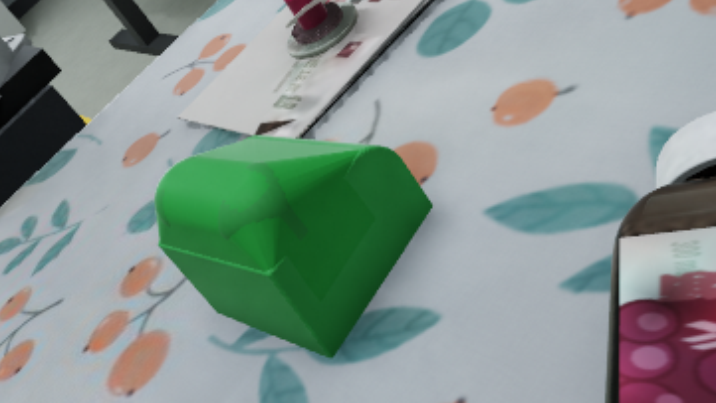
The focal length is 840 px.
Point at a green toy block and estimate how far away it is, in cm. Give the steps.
Pixel: (354, 211)
Edge pixels: (192, 156), (382, 283)
Apparent span = sqrt((382 - 192)^2 + (283 - 156)^2) = 229 px
Real span ≈ 7.6 cm
Distance from the camera = focal length * real span / apparent span = 840 * 7.6 / 229 = 27.9 cm
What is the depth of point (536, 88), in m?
0.31
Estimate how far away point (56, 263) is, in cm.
42.5
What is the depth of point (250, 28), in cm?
49.6
